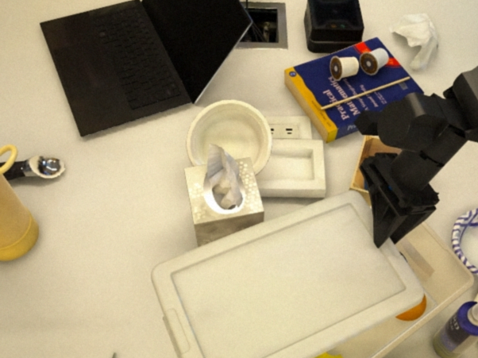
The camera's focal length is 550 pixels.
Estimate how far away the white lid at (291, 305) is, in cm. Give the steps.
Real span ≈ 20.4 cm
Edge pixels: (253, 225), (316, 356)
Apparent span = √((316 - 253)² + (356 - 225)²) = 145 px
Depth = focal length × real span / apparent span = 550 × 20.4 / 145 = 77.4 cm
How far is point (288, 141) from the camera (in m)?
1.075
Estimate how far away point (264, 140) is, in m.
1.013
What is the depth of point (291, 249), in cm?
78.5
